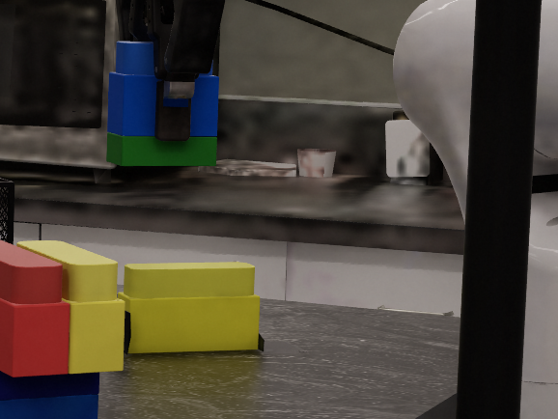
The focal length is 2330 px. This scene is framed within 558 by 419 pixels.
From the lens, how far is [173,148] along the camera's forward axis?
1468 mm

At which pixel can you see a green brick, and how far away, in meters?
(166, 150), 1.467 meters

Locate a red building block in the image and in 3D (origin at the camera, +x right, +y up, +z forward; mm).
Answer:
(5, 283), at (-145, -39, 1236)

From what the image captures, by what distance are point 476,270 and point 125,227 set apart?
227.5 cm

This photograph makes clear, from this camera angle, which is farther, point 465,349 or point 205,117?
point 205,117

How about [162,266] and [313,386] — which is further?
[162,266]

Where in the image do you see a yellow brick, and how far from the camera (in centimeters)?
[159,300], 161.4 centimeters

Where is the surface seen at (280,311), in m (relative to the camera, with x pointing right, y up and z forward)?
(0.001, -0.079, 1.819)

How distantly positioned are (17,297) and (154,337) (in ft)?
1.301

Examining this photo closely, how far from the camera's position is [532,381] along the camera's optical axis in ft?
4.856

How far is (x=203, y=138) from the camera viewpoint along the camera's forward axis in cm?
147.5

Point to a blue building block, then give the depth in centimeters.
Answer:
(137,90), 145.5 centimeters

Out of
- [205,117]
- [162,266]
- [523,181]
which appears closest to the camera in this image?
[523,181]

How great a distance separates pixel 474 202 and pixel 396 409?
28.4 cm

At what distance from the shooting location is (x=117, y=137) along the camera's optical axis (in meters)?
1.464

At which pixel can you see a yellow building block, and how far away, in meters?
(88, 283), 1.240 meters

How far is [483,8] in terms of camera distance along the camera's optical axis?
1.200 metres

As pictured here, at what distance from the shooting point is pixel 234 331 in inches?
64.43

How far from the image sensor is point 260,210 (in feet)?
11.283

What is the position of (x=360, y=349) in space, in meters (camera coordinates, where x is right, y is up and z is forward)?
(0.058, -0.100, 1.666)

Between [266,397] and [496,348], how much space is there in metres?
0.303

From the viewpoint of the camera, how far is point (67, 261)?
4.095ft
